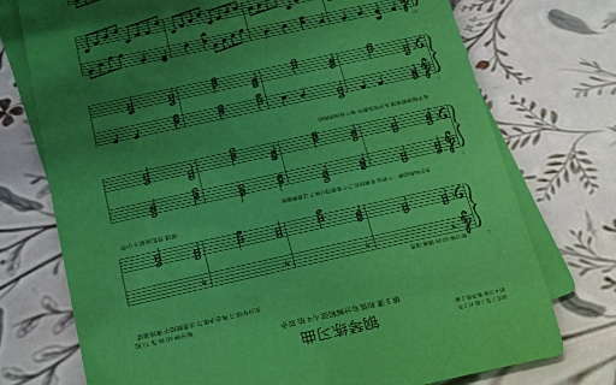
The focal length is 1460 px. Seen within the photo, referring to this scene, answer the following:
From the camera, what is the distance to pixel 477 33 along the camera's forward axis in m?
0.726

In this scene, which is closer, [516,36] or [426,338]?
[426,338]

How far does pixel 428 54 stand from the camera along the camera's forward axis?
71.6 centimetres

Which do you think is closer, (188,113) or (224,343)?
(224,343)

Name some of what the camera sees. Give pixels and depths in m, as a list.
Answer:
- green music sheet (558, 282): 0.659 m

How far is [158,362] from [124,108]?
133 mm

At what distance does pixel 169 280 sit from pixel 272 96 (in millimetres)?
108

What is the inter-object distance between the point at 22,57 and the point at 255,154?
0.129 m

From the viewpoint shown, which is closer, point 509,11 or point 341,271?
point 341,271

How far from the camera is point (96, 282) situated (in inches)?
25.95

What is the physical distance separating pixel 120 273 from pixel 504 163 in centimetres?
18.7

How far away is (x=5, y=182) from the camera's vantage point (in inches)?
27.06

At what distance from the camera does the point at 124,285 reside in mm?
658

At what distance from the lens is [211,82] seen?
71.0cm

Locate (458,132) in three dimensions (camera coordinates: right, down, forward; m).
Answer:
(0.072, -0.028, 0.695)

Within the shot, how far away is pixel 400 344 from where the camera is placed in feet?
2.112

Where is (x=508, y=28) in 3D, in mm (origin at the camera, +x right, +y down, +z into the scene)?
(100, -82, 728)

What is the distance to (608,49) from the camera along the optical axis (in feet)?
2.366
